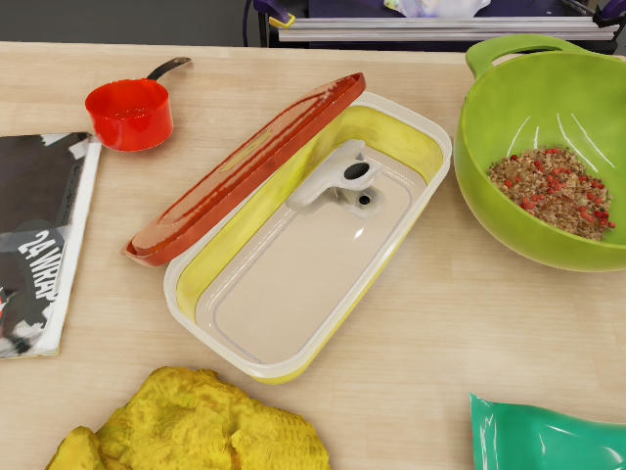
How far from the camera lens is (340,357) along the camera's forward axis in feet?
1.137

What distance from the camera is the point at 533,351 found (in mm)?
347

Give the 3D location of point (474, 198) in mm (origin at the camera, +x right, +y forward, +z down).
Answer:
(116, 337, -26)

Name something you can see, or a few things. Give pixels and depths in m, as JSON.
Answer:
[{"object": "red cup", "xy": [116, 115], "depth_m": 0.466}, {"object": "white bag clip", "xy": [349, 175], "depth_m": 0.373}, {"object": "green bowl", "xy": [515, 101], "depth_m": 0.414}, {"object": "red lunchbox lid", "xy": [293, 129], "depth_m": 0.351}]

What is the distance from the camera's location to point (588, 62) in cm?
38.5

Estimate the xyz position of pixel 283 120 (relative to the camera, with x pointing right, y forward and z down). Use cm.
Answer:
(-2.6, 40.2, -9.8)

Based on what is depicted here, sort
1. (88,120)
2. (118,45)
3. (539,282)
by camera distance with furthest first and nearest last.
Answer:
(118,45)
(88,120)
(539,282)

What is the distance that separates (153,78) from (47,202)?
0.504 feet

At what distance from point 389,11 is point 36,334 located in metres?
0.760

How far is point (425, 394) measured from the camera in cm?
33.2

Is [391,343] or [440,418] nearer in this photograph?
[440,418]

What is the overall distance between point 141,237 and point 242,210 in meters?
0.082

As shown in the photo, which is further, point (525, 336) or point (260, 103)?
point (260, 103)

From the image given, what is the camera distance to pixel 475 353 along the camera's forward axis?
0.346m

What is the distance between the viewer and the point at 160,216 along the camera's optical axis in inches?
14.96

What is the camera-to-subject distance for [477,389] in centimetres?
33.4

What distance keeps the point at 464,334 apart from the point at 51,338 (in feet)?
1.022

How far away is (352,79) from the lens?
15.15 inches
